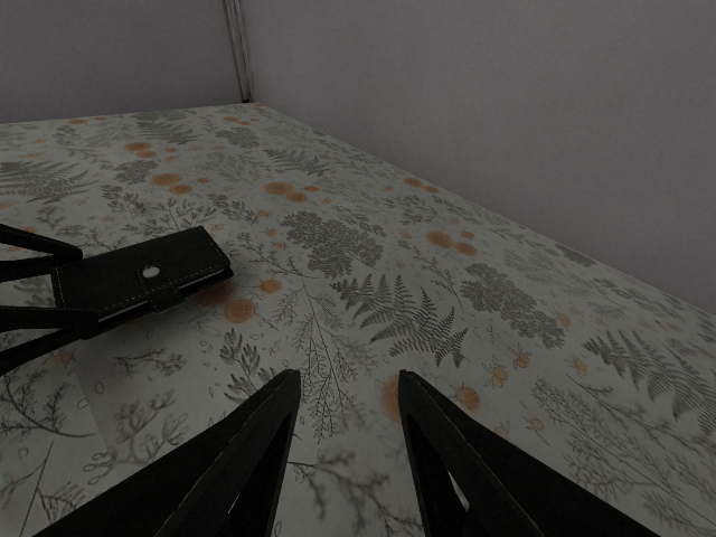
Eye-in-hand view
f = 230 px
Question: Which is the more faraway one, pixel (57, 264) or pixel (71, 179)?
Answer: pixel (71, 179)

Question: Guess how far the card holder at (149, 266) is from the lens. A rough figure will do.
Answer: 18 cm

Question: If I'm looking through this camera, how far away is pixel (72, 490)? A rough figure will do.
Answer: 14 cm

